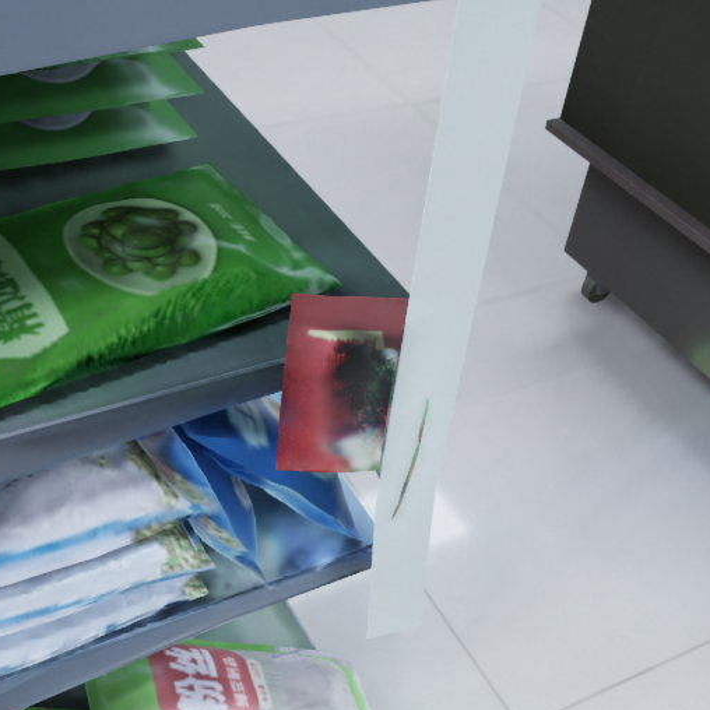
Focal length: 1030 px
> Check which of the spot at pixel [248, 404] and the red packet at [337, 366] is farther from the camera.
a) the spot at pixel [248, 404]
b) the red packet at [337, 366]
a
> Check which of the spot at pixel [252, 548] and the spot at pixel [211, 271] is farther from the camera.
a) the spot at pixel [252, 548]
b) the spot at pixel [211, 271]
a
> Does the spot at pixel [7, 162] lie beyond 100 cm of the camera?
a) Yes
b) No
b
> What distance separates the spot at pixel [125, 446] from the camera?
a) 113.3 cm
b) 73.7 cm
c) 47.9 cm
b
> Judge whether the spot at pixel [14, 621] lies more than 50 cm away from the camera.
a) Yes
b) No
a
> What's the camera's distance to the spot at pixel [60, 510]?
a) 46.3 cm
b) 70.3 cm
b
